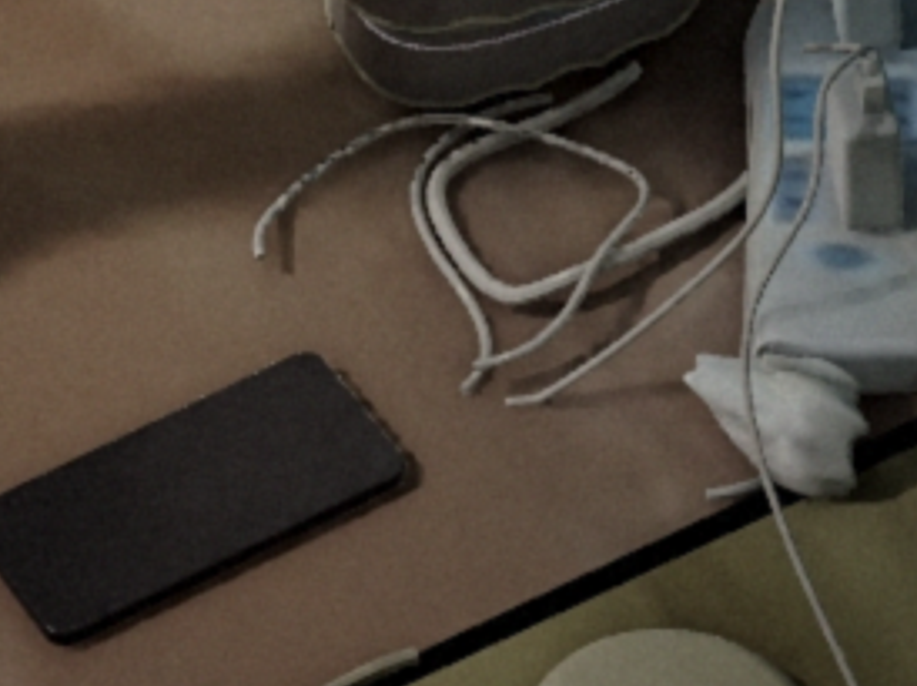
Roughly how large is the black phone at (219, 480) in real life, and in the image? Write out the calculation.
Real size ≈ 15.0 cm
Endpoints: (4, 585), (364, 410)
Apparent size = √((364 − 4)² + (585 − 410)²) = 400 px
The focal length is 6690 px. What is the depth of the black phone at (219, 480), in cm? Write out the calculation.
Depth = focal length × real size / apparent size = 6690 × 15.0 / 400 = 250.9 cm
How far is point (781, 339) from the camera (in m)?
2.420
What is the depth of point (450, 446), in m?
2.438
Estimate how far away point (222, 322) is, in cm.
248.7
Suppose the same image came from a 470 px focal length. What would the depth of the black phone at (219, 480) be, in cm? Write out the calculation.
Depth = focal length × real size / apparent size = 470 × 15.0 / 400 = 17.6 cm
